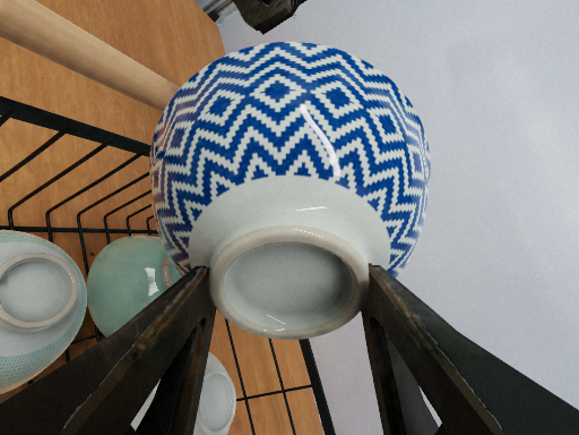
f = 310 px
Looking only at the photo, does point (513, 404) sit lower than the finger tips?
yes
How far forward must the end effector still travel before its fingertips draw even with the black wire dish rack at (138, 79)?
108 millimetres
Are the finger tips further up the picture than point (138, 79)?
no
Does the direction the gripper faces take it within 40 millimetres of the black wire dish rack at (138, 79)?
no
